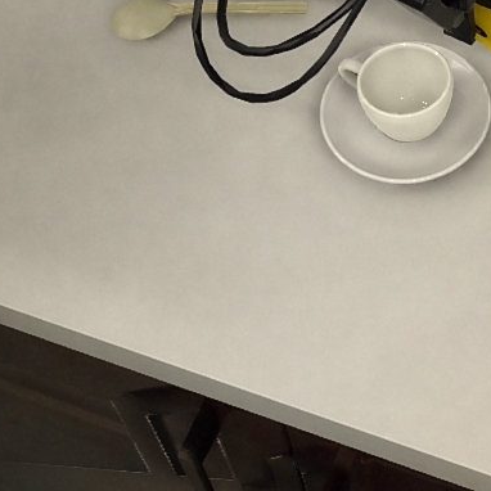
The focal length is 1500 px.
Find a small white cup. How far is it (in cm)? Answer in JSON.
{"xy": [393, 93], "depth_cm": 104.0}
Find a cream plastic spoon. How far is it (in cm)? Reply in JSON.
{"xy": [149, 14], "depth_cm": 111.1}
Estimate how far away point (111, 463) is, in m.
1.340
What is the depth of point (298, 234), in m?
1.008
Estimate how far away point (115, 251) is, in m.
1.013
